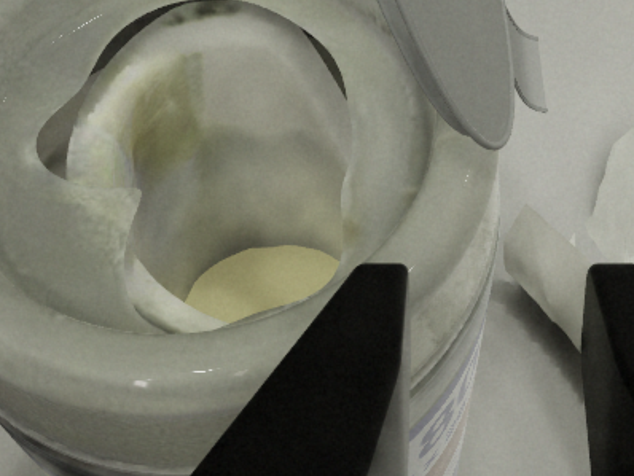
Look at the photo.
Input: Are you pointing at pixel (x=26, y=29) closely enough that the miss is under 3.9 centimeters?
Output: no
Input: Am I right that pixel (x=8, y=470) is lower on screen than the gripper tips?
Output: yes
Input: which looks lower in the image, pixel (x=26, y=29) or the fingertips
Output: the fingertips
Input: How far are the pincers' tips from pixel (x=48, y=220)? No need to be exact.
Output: about 12 centimeters
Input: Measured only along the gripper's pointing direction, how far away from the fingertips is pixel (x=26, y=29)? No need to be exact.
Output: about 11 centimeters
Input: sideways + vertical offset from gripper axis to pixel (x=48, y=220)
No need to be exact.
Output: left: 7 centimeters, down: 5 centimeters
